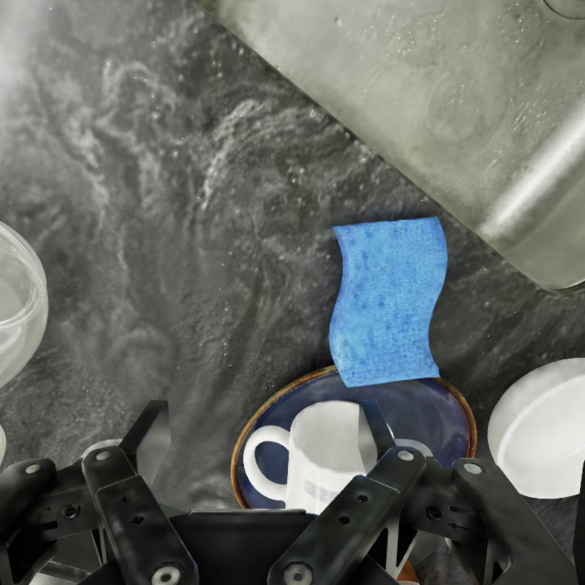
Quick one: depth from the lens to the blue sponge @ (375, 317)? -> 27.3cm.
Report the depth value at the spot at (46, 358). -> 29.9cm.
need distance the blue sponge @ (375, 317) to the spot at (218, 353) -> 12.7cm.
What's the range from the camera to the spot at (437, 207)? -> 28.4cm.
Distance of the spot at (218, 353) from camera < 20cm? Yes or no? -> No.
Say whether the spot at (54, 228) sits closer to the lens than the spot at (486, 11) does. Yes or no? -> Yes.
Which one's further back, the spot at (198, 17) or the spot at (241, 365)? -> The spot at (241, 365).
